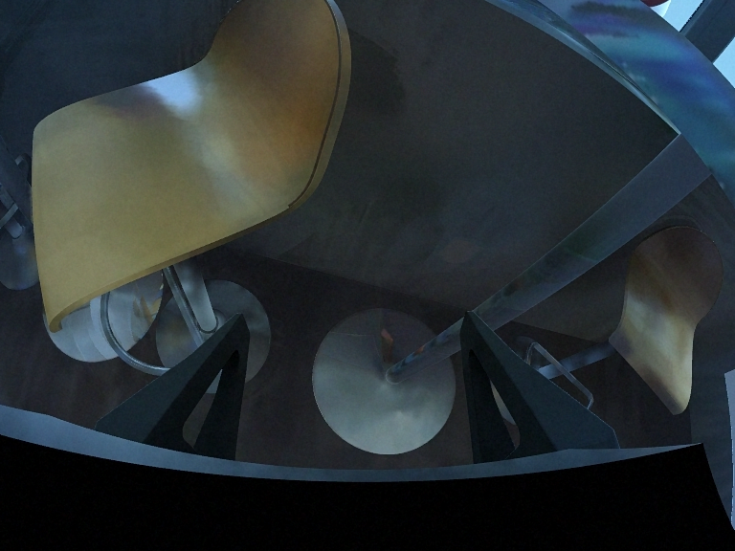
Could you figure out which of the spot at x=572, y=413 and the stool at x=665, y=297 is farther away? Answer: The stool at x=665, y=297
Please give distance of the spot at x=624, y=334 from the stool at x=665, y=297. Answer: 29.9 cm
Quick one: depth of the spot at x=80, y=174? Answer: 30.4 cm
the spot at x=249, y=79 further than 90 cm from cam
Reply YES or NO. Answer: NO
Which is closest to the camera between the spot at x=481, y=492 and the spot at x=523, y=405? Answer: The spot at x=481, y=492
